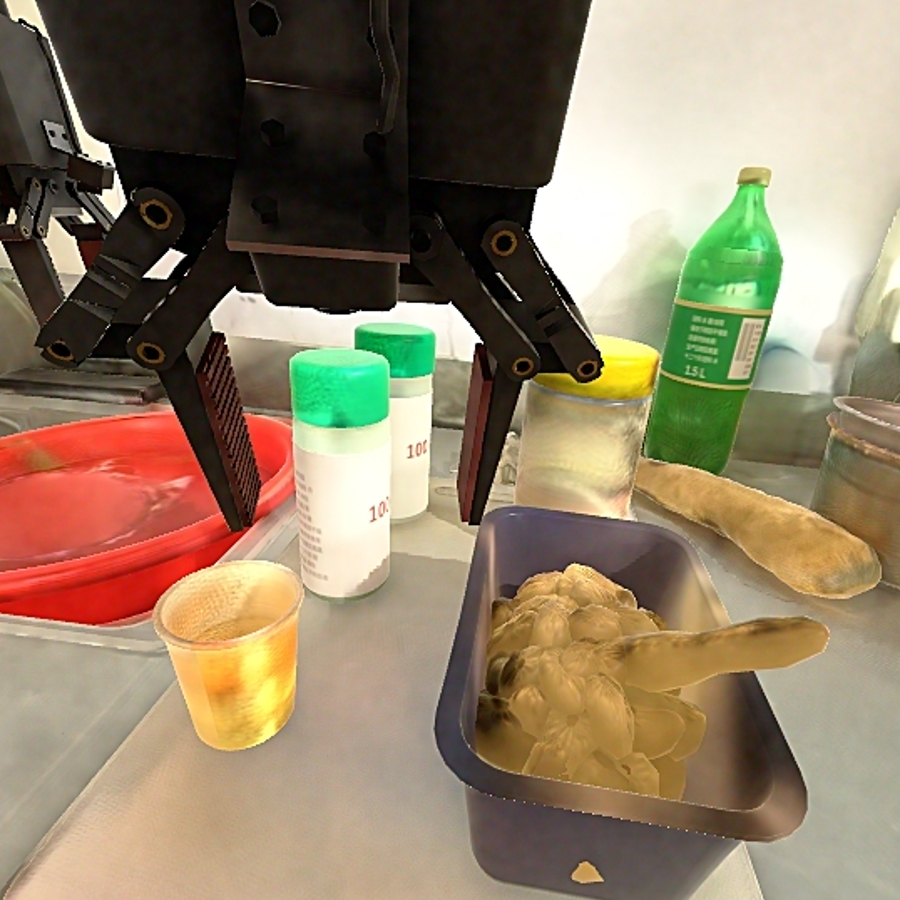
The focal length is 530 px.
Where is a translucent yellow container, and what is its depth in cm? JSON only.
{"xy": [243, 626], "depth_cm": 26.8}
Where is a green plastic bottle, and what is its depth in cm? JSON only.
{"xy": [695, 407], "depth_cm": 58.7}
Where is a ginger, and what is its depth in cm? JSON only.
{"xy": [572, 715], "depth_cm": 20.0}
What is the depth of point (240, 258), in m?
0.118
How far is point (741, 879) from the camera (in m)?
0.217
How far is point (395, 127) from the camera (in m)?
0.092
